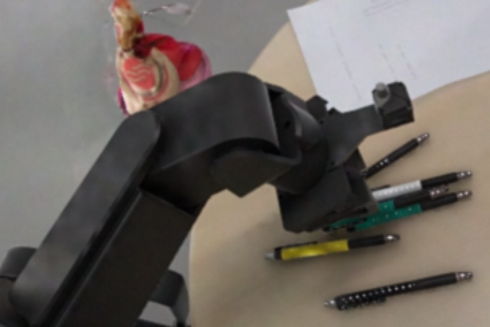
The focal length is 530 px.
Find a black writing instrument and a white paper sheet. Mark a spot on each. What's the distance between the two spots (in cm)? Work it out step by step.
Black writing instrument: at (376, 295), depth: about 50.5 cm
White paper sheet: at (432, 37), depth: about 66.9 cm
Gap in the image plane: about 27.8 cm
Depth gap = 66.9 - 50.5 = 16.4 cm
Straight-line distance = sqrt(gap in the image plane^2 + depth gap^2) = sqrt(27.8^2 + 16.4^2) = 32.3 cm
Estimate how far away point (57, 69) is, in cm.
201.3
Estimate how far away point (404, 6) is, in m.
0.71
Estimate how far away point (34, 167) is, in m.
1.76
